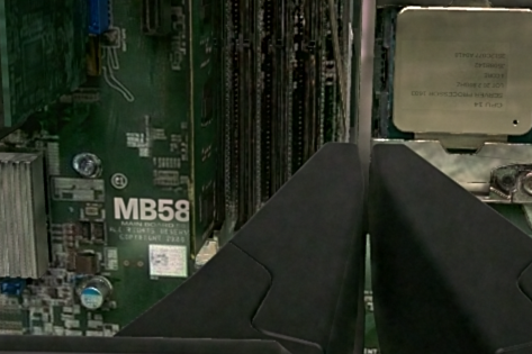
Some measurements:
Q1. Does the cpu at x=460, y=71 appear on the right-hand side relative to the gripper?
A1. Yes.

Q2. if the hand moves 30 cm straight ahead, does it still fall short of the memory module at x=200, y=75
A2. No.

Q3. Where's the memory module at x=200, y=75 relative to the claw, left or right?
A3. Left.

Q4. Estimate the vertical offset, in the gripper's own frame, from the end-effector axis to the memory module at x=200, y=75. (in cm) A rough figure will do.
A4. Down 4 cm.

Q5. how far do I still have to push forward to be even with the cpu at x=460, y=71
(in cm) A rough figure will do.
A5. 15 cm.

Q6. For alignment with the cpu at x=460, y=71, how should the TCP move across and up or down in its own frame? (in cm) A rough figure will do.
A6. Right 4 cm and down 4 cm.

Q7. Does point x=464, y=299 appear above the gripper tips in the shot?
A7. No.

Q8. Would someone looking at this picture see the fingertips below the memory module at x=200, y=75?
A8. Yes.

